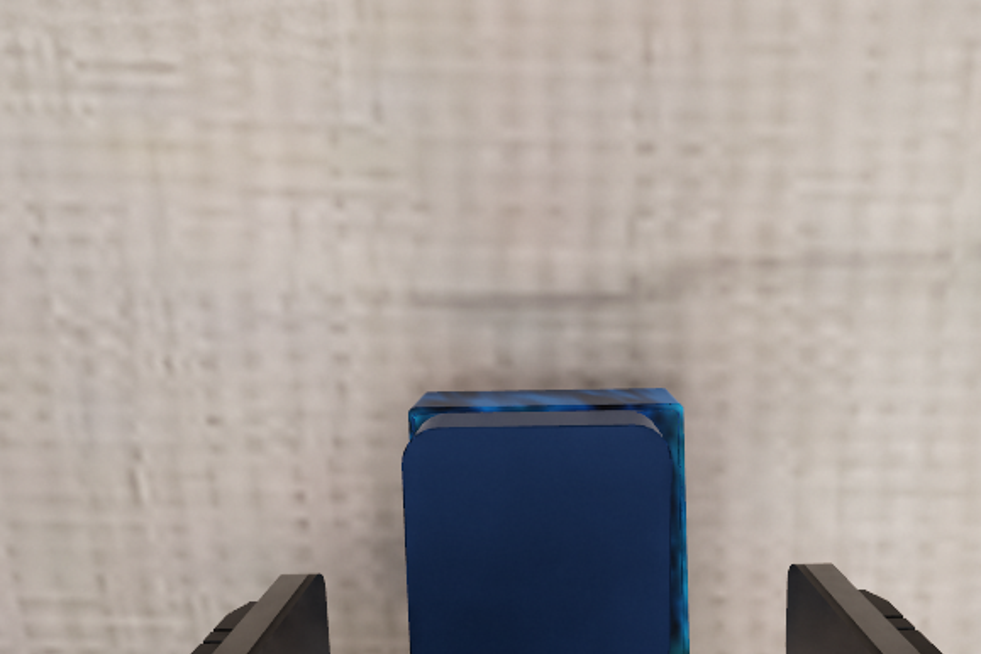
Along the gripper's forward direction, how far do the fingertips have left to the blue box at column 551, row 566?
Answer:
The blue box at column 551, row 566: 2.1 centimetres.
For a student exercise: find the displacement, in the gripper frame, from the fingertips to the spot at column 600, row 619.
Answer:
It's 1.0 centimetres to the right, 1.3 centimetres down and 2.1 centimetres forward.
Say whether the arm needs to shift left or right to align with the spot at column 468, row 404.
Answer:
Left.
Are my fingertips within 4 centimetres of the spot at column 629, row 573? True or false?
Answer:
true
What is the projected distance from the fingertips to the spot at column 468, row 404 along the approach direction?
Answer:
Roughly 4.1 centimetres.
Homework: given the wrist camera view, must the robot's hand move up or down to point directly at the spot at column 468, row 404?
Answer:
That's a move up.
